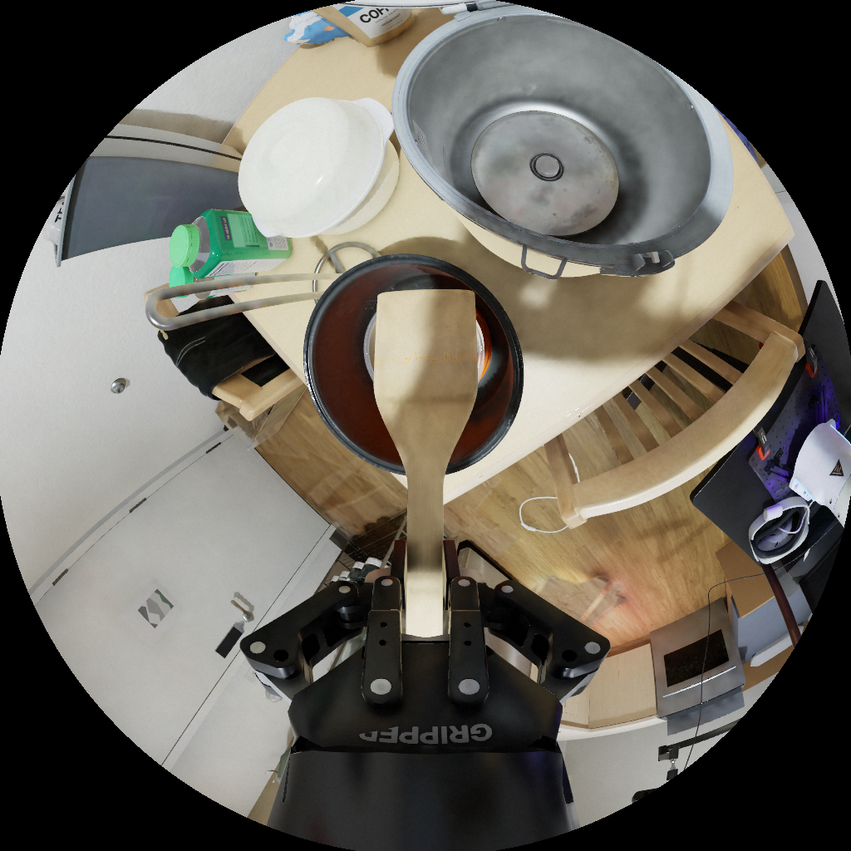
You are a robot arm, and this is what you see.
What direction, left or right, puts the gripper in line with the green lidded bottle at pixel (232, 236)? left
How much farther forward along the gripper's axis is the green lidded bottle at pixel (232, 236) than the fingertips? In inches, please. 6.5 in
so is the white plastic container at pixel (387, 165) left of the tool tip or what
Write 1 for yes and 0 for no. 1
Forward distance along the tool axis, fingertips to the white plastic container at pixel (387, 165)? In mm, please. 170 mm
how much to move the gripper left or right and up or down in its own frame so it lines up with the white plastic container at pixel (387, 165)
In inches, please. 1.9 in to the left and 15.0 in up
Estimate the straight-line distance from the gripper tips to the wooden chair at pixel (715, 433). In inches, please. 15.9 in
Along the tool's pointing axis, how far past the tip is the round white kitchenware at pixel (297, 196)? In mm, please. 118 mm
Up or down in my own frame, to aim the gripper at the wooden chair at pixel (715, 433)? up
